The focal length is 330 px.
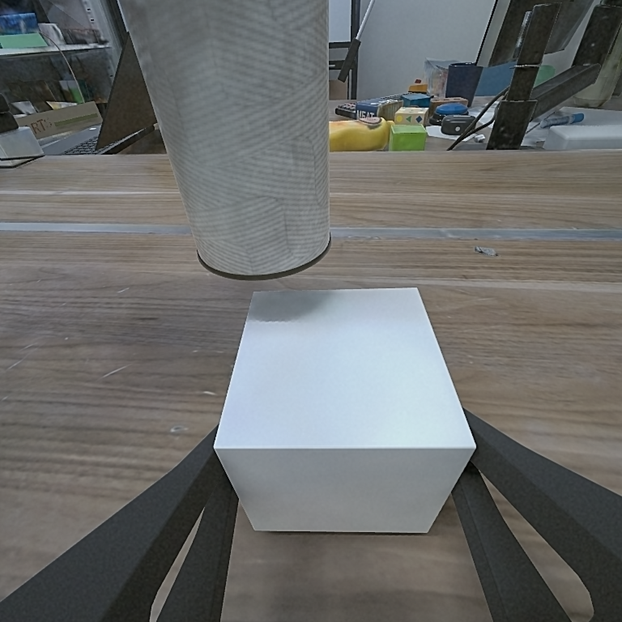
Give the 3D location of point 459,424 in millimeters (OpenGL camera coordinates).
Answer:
(38, -29, -84)

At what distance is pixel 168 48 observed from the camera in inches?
2.60

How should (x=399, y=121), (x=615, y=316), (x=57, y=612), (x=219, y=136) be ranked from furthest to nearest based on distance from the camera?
(x=399, y=121) > (x=615, y=316) > (x=219, y=136) > (x=57, y=612)

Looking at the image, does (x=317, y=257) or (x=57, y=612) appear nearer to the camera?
(x=57, y=612)

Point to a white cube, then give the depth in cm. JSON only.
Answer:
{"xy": [314, 456], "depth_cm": 8.4}

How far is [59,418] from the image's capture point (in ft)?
0.58

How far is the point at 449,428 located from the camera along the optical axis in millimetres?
83

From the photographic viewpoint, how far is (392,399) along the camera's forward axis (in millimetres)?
91

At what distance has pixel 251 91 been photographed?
0.07 m

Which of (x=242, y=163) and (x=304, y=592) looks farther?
(x=304, y=592)

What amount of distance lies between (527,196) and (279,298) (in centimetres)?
36.1

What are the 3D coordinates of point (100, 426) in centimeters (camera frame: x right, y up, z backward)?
(-11.0, -6.0, -17.1)

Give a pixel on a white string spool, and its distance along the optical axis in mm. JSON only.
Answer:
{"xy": [230, 88], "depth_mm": 69}

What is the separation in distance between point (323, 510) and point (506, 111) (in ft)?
2.00

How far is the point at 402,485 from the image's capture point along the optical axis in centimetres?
9.5

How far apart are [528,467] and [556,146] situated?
650mm

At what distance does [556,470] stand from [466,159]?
1.617ft

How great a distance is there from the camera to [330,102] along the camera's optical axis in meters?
1.07

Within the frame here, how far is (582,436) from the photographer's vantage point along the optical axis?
155 mm
